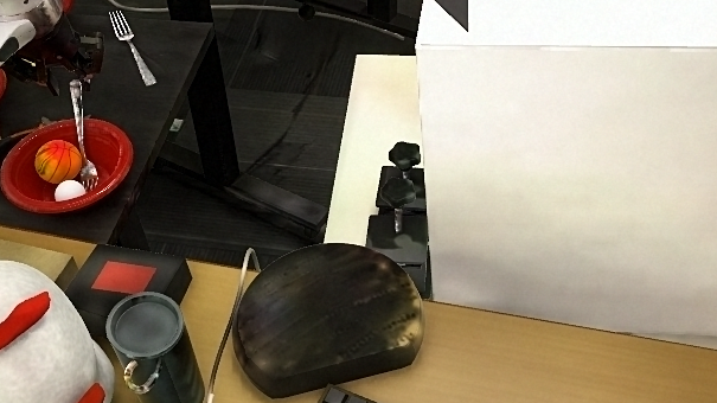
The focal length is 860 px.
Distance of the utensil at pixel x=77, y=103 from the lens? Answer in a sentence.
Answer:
Along the camera's viewing axis, the utensil at pixel x=77, y=103 is 119.2 cm out.
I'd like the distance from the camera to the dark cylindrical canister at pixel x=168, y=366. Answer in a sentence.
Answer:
From the look of it, the dark cylindrical canister at pixel x=168, y=366 is 82.2 cm from the camera.
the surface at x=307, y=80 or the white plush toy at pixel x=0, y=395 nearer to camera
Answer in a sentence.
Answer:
Weighing the surface at x=307, y=80 against the white plush toy at pixel x=0, y=395 for camera distance, the nearer is the white plush toy at pixel x=0, y=395.
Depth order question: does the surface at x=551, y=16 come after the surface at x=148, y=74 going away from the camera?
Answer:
no
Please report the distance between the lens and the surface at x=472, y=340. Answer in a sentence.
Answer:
From the viewpoint of this photo, the surface at x=472, y=340 is 94.5 cm away.
